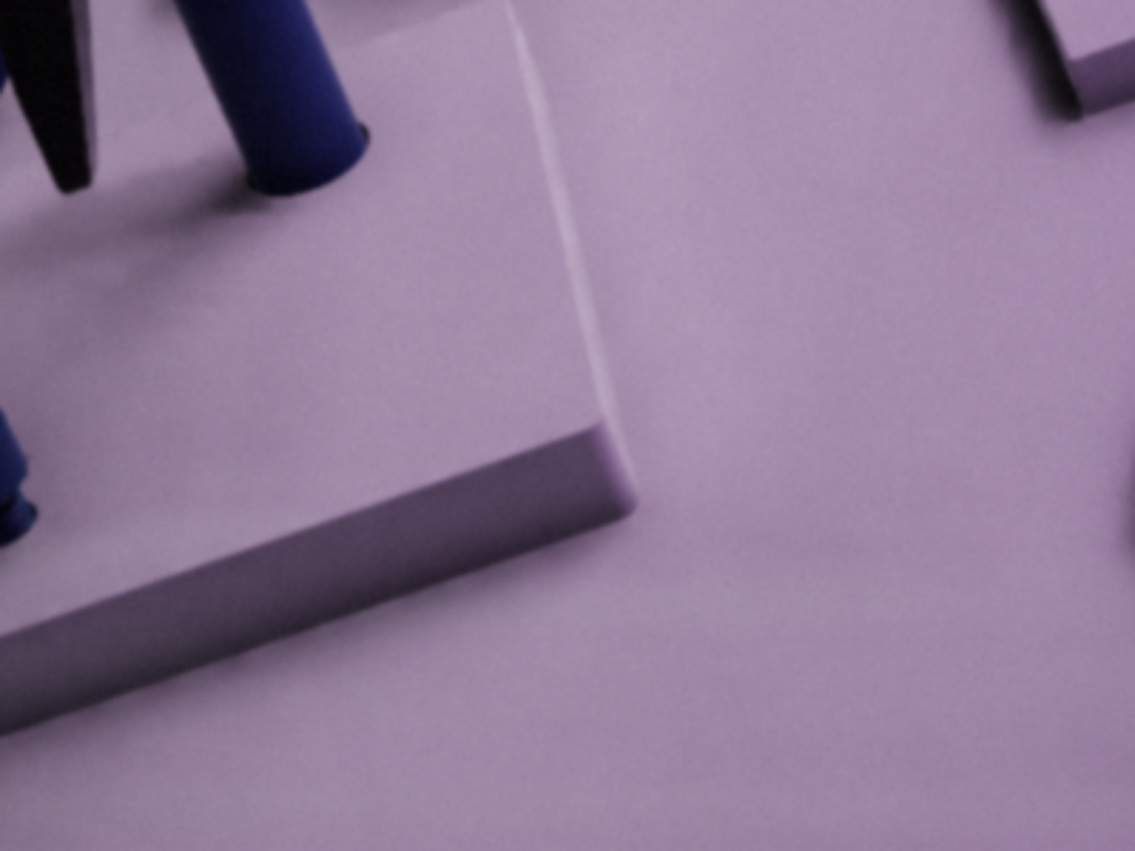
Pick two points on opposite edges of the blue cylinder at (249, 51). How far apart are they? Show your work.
Real size ≈ 1.5 cm
Opposite edges: (205, 72), (315, 22)
Apparent size = √((315 - 205)² + (72 - 22)²) = 121 px
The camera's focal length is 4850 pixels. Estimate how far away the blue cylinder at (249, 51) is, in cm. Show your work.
Distance = focal length × real size / apparent size = 4850 × 1.5 / 121 = 60.1 cm
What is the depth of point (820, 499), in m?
0.56
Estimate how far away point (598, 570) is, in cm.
56.0
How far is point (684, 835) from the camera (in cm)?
51.7
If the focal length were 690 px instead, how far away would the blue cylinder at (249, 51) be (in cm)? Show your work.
Distance = focal length × real size / apparent size = 690 × 1.5 / 121 = 8.6 cm
